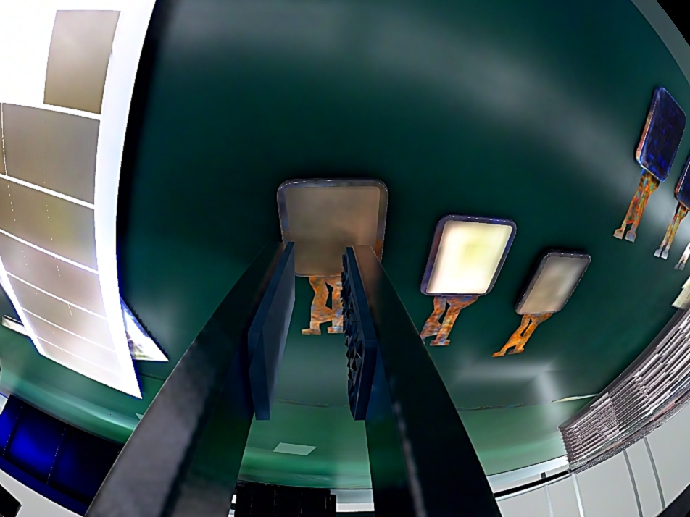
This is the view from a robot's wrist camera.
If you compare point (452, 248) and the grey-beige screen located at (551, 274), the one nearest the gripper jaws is point (452, 248).
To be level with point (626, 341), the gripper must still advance 1.7 inches.
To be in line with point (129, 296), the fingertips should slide 3.7 inches to the left.
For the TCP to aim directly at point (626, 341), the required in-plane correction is 10.4 inches to the right and 3.0 inches down.
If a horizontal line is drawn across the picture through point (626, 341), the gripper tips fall above it.
